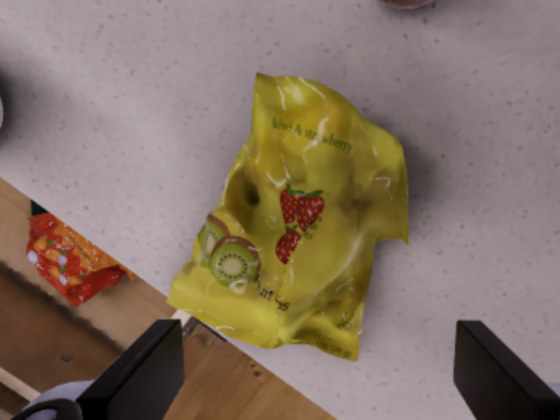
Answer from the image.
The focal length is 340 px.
Q: Is the point at x=152, y=363 in front of the point at x=312, y=203, as seen from the camera?
A: Yes
B: No
A: A
Q: Is the yellow chip bag seen at x=327, y=166 in front of the point at x=18, y=43, as seen from the camera?
A: No
B: Yes
A: B
Q: Is the point at x=196, y=407 in front of the point at x=323, y=242, as seen from the camera?
A: Yes
B: No
A: B
Q: Is the point at x=6, y=126 in front of the point at x=41, y=253, as seen from the camera?
A: Yes
B: No
A: A
